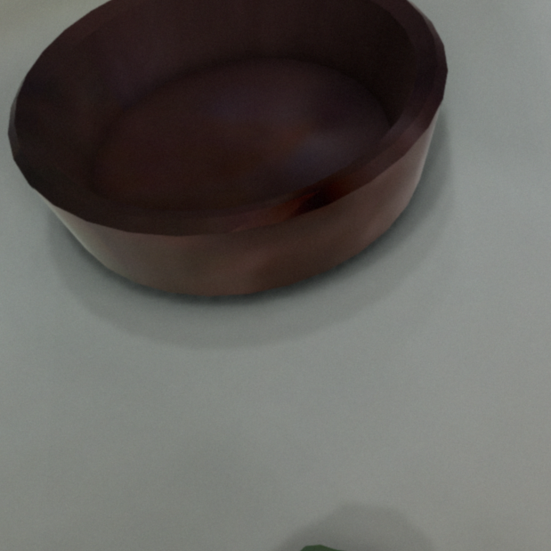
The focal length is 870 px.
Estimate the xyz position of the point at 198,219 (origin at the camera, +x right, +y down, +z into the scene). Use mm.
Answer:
(-13, -10, 147)

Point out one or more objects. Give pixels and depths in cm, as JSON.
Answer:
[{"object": "reddish-brown dish", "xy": [170, 166], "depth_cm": 18.9}]

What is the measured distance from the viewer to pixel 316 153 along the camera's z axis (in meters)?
0.185

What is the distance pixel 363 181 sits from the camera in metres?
0.149

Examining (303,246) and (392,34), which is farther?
(392,34)

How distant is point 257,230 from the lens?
147 millimetres

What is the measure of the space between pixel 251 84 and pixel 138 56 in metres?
0.028

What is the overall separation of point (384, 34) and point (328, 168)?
0.033 metres

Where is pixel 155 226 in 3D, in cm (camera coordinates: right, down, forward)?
(-2.0, -0.8, 14.8)

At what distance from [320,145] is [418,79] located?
0.029 meters

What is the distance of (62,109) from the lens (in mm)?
187

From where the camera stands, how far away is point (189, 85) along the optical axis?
0.208 m

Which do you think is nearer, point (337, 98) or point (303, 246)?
point (303, 246)

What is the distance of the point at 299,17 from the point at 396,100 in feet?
0.120

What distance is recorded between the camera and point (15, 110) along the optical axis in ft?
0.573

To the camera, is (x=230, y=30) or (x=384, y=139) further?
(x=230, y=30)

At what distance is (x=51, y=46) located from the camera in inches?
7.46

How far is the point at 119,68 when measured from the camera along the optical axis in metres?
0.201
